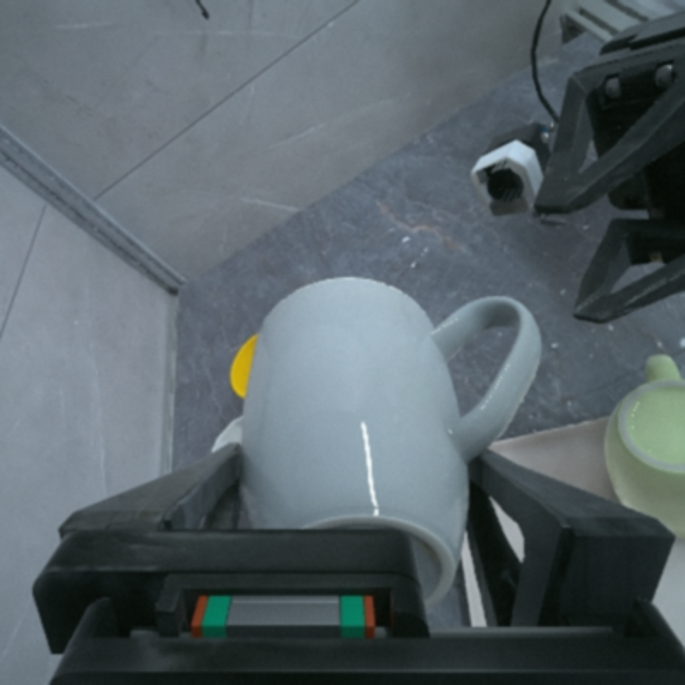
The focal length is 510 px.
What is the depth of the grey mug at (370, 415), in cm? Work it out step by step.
Real size: about 8.1 cm
Edge pixels: (250, 368), (474, 457)
Apparent size = sqrt((474 - 250)^2 + (457 - 368)^2) = 241 px
Distance = focal length * real size / apparent size = 510 * 8.1 / 241 = 17.1 cm
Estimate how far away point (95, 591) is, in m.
0.093
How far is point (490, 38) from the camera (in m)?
0.719
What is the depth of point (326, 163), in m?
0.819
